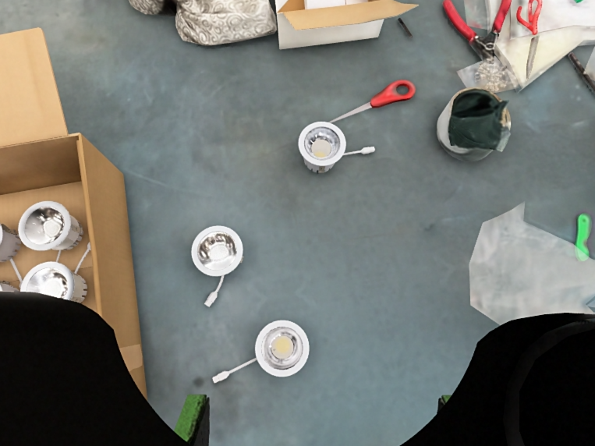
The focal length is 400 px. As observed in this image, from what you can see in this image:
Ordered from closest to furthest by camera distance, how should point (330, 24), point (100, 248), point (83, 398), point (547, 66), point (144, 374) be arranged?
point (83, 398) → point (100, 248) → point (144, 374) → point (330, 24) → point (547, 66)

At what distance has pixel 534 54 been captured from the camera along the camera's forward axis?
0.628 m

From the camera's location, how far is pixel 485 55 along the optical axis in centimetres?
63.0

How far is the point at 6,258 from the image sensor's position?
21.25 inches

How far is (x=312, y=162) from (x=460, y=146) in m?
0.218

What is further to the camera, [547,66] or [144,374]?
[547,66]

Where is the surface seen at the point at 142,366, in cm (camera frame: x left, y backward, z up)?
(20.2, -51.8, -18.6)

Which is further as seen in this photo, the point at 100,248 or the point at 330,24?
the point at 330,24

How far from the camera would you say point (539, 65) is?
629 millimetres

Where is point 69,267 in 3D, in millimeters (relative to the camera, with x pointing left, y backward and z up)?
(314, -549, -61)

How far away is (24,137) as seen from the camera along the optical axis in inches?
17.56

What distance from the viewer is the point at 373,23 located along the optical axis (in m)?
0.615

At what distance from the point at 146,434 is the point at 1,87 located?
56.2 centimetres

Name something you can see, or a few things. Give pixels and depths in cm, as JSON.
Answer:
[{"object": "white led fixture", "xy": [282, 353], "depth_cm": 49.4}, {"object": "cup", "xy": [479, 116], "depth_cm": 55.2}, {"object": "small carton", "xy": [370, 16], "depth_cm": 56.2}]

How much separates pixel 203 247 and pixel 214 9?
14.32 inches

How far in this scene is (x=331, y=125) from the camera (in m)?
0.554

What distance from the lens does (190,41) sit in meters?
0.640

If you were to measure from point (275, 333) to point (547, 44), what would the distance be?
2.038 ft
